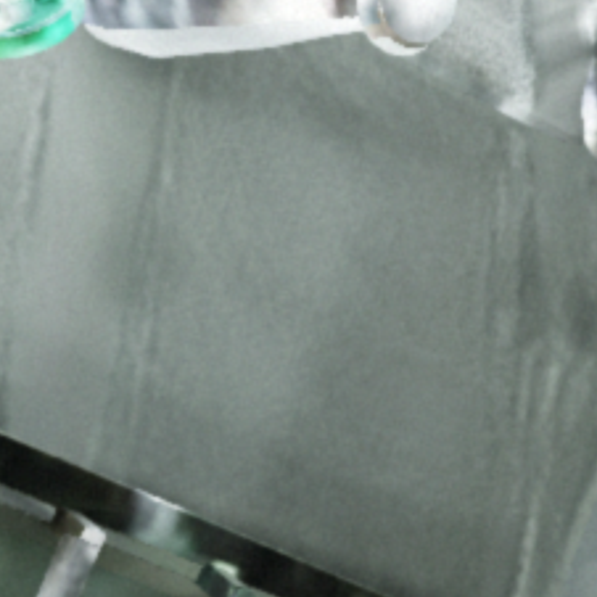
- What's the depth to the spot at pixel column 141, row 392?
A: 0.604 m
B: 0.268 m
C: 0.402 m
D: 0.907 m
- D: 0.907 m
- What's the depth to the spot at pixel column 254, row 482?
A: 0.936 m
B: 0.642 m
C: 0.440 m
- A: 0.936 m
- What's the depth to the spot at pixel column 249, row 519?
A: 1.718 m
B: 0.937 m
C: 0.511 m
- B: 0.937 m
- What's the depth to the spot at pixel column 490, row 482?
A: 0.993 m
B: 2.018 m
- A: 0.993 m
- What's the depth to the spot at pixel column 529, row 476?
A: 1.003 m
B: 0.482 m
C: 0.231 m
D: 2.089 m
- A: 1.003 m
